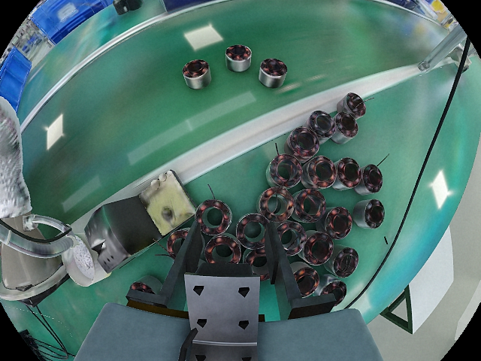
Along the tool's pointing axis, how far past the tip is the surface at (x=264, y=223)? -> 44 mm
What lateral correction lines the TCP up with the surface at (x=164, y=73)? -> left: 140 mm
hey which is nearer the gripper tips, the stator at (x=347, y=170) or the surface at (x=113, y=112)? -> the stator at (x=347, y=170)
Advance the TCP 300 mm along its approach direction: would it remain short of the surface at (x=164, y=73)? -> no
Gripper needs to go left or right to reach the surface at (x=264, y=223)? -> right
